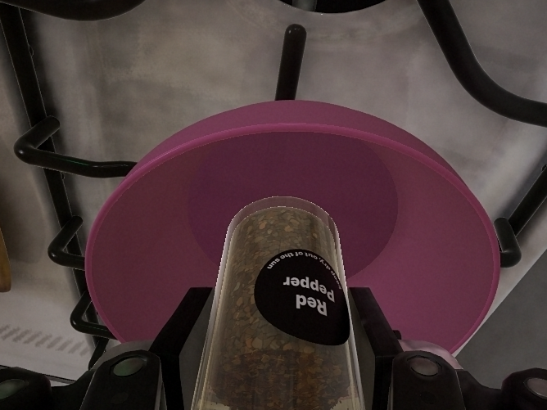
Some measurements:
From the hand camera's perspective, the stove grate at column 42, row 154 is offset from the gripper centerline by 4.8 cm up.
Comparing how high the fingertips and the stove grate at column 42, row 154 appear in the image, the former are lower.
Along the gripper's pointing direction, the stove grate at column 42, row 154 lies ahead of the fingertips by 4.0 cm.
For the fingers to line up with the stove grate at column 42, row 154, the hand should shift 9.5 cm left.
